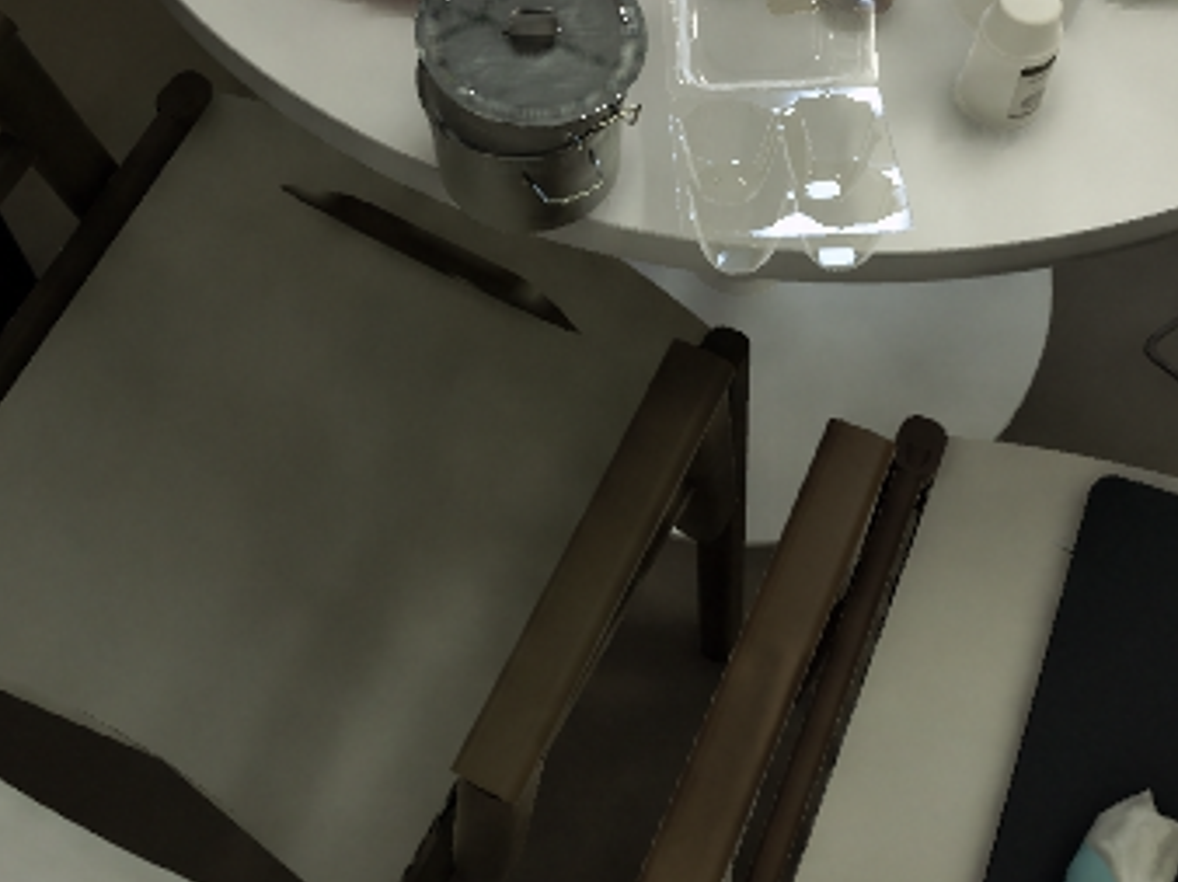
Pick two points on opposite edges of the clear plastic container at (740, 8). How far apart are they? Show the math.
Physical size ~ 10.1 cm
Edge pixels: (665, 86), (877, 66)
Size in pixels = sqrt((877 - 665)**2 + (86 - 66)**2) = 213 px
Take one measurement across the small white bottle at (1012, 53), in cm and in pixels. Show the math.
Physical size ~ 3.8 cm
Edge pixels: (973, 43), (1052, 64)
Size in pixels = sqrt((1052 - 973)**2 + (64 - 43)**2) = 82 px
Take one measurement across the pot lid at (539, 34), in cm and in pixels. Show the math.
Physical size ~ 10.1 cm
Edge pixels: (415, 34), (647, 34)
Size in pixels = 647 - 415 = 232 px
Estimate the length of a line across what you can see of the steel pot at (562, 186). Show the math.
Physical size ~ 8.9 cm
Edge pixels: (432, 137), (609, 189)
Size in pixels = sqrt((609 - 432)**2 + (189 - 137)**2) = 184 px
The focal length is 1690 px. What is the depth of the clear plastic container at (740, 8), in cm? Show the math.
Distance from the camera = focal length * physical size / size in pixels = 1690 * 10.1 / 213 = 80.1 cm
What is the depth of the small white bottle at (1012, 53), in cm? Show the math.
Distance from the camera = focal length * physical size / size in pixels = 1690 * 3.8 / 82 = 78.3 cm
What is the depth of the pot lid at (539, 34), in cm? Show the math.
Distance from the camera = focal length * physical size / size in pixels = 1690 * 10.1 / 232 = 73.6 cm
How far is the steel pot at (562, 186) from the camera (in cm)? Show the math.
Distance from the camera = focal length * physical size / size in pixels = 1690 * 8.9 / 184 = 81.7 cm
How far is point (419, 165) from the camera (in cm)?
82.2
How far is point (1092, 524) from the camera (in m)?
1.04
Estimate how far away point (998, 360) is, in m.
1.58
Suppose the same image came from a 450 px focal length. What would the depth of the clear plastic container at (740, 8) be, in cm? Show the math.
Distance from the camera = focal length * physical size / size in pixels = 450 * 10.1 / 213 = 21.3 cm
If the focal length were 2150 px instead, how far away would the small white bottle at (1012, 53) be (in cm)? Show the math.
Distance from the camera = focal length * physical size / size in pixels = 2150 * 3.8 / 82 = 99.6 cm
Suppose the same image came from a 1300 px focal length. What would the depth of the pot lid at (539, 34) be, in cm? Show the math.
Distance from the camera = focal length * physical size / size in pixels = 1300 * 10.1 / 232 = 56.6 cm
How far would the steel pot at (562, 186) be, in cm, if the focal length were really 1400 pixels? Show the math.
Distance from the camera = focal length * physical size / size in pixels = 1400 * 8.9 / 184 = 67.7 cm
